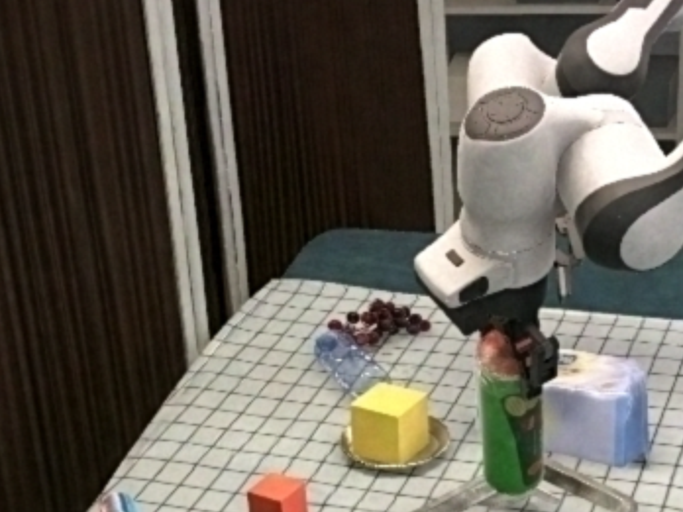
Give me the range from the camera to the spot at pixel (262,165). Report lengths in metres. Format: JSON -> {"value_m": 2.61}
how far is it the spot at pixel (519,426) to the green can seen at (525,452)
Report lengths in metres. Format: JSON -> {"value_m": 0.05}
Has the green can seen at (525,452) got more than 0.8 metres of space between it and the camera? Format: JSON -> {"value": true}
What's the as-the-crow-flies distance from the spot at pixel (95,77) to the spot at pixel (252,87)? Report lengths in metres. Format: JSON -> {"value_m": 0.71}
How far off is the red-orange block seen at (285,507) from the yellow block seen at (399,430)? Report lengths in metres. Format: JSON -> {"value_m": 0.19}
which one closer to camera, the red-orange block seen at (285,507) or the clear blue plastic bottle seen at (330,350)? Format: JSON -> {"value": "red-orange block"}
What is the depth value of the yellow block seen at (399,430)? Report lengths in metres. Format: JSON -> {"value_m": 1.74}
